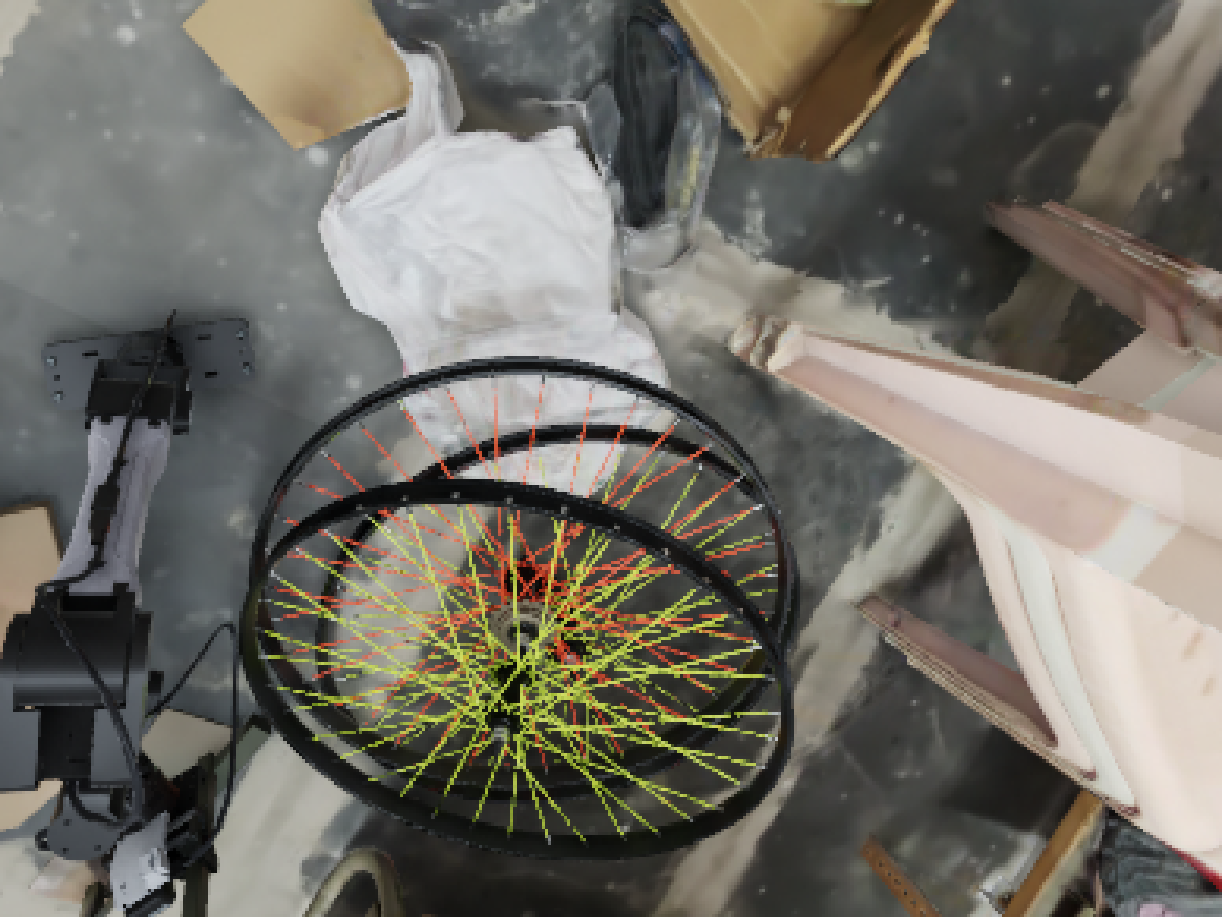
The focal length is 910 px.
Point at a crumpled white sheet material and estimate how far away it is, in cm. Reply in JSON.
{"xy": [489, 259], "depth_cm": 94.0}
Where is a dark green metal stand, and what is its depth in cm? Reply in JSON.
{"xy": [83, 877], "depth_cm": 108.0}
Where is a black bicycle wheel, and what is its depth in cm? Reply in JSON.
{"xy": [625, 527], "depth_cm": 81.0}
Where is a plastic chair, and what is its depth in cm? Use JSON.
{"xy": [1138, 657], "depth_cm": 75.2}
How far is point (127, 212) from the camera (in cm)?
93.5
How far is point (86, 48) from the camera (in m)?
0.891
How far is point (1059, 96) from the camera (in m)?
1.249
